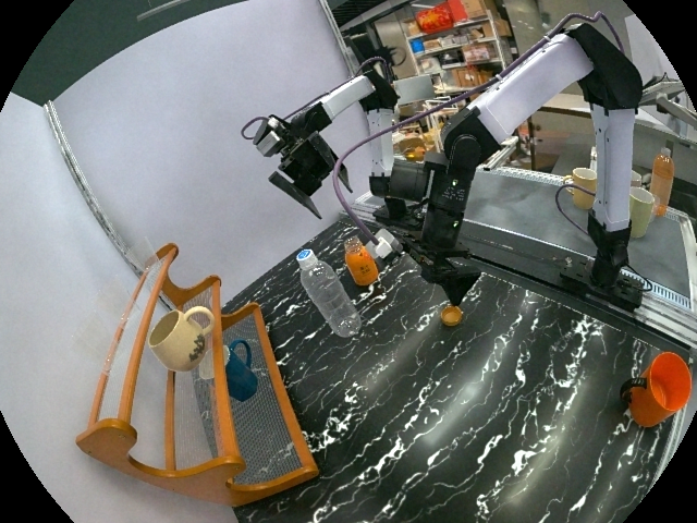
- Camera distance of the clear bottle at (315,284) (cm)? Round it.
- approximately 44 cm
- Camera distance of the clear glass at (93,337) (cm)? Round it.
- approximately 19 cm
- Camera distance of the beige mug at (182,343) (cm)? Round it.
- approximately 35 cm
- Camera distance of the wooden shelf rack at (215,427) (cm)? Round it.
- approximately 28 cm
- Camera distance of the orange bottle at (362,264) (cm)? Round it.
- approximately 60 cm
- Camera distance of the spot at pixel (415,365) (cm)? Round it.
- approximately 43 cm
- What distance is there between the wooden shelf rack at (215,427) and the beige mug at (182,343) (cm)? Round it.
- approximately 15 cm
